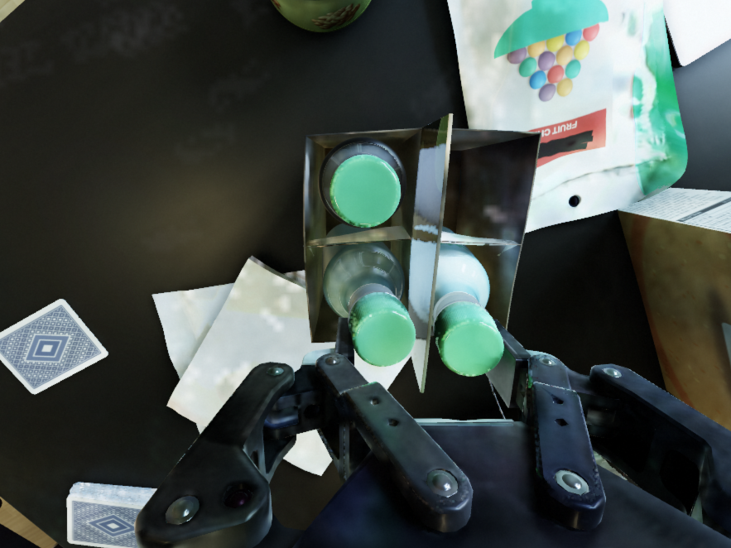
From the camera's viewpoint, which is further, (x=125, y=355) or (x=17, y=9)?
(x=125, y=355)

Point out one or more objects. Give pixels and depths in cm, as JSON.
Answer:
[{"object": "single card", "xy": [39, 344], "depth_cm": 31.4}]

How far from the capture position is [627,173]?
0.269 m

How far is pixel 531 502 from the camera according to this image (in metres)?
0.073

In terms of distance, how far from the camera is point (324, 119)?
266 millimetres

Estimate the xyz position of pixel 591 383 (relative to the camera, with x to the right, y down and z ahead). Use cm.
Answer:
(7.7, 3.7, 12.1)

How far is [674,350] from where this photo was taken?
306 millimetres

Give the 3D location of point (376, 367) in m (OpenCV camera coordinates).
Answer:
(0.010, 0.084, 0.321)

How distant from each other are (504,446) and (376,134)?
14.4 centimetres

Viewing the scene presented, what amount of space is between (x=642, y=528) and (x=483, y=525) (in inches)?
1.18

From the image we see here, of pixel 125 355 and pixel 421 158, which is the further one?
pixel 125 355

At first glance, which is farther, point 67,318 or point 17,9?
point 67,318

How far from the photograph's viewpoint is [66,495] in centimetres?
36.6

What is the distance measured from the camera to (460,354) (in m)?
0.138

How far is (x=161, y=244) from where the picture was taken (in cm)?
29.1

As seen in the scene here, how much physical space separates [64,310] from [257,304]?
0.567 feet

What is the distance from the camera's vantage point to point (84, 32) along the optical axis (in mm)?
244

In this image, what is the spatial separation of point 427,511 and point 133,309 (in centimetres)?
32.4
